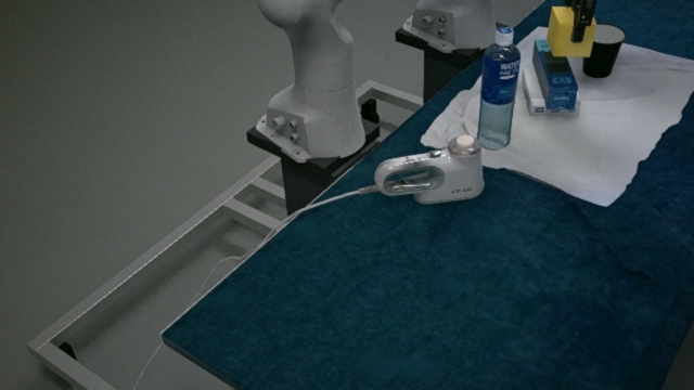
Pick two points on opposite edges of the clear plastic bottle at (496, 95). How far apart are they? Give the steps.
Actual size ≈ 6.2 cm
Edges: (480, 94), (515, 98)
Apparent size = √((515 - 480)² + (98 - 94)²) = 35 px
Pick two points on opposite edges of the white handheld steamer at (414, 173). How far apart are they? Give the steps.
Actual size ≈ 19.1 cm
Edges: (374, 179), (482, 165)
Apparent size = √((482 - 374)² + (179 - 165)²) = 109 px
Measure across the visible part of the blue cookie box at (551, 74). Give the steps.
Actual size ≈ 7.1 cm
Edges: (538, 79), (571, 69)
Apparent size = √((571 - 538)² + (79 - 69)²) = 34 px
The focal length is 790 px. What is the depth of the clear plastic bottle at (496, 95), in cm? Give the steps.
Depth = focal length · actual size / apparent size = 790 · 6.2 / 35 = 139.9 cm
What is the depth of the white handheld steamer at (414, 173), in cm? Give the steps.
Depth = focal length · actual size / apparent size = 790 · 19.1 / 109 = 138.4 cm
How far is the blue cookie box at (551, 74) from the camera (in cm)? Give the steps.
Depth = focal length · actual size / apparent size = 790 · 7.1 / 34 = 165.0 cm
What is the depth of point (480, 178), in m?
1.395
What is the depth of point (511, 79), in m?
1.402
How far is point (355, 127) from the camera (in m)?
1.488
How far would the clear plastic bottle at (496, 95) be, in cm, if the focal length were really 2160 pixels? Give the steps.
Depth = focal length · actual size / apparent size = 2160 · 6.2 / 35 = 382.6 cm
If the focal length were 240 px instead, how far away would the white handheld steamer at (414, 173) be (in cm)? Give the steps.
Depth = focal length · actual size / apparent size = 240 · 19.1 / 109 = 42.1 cm
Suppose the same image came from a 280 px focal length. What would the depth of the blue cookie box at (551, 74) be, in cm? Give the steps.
Depth = focal length · actual size / apparent size = 280 · 7.1 / 34 = 58.5 cm
